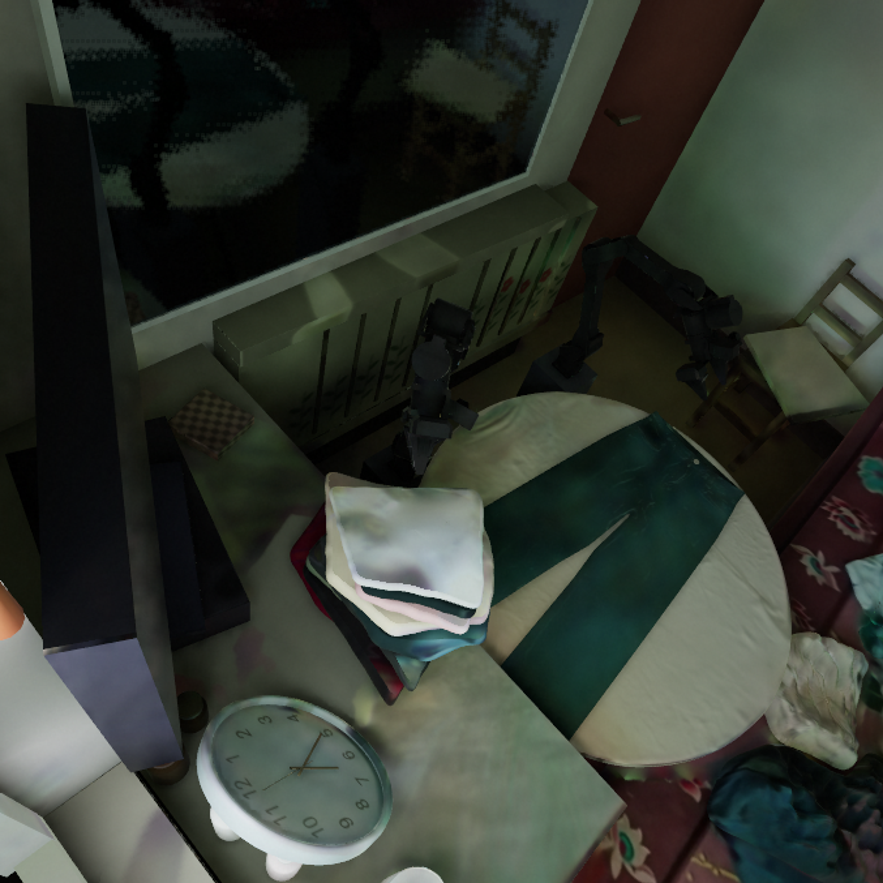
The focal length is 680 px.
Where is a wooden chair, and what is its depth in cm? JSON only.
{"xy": [757, 367], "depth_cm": 266.5}
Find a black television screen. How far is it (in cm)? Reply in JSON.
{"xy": [104, 641], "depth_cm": 57.5}
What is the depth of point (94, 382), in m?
0.697
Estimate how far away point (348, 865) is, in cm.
110.4
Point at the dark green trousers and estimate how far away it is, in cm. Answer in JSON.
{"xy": [673, 544], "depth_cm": 170.7}
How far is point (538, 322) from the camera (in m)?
2.688
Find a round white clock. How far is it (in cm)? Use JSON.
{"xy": [291, 805], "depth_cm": 97.4}
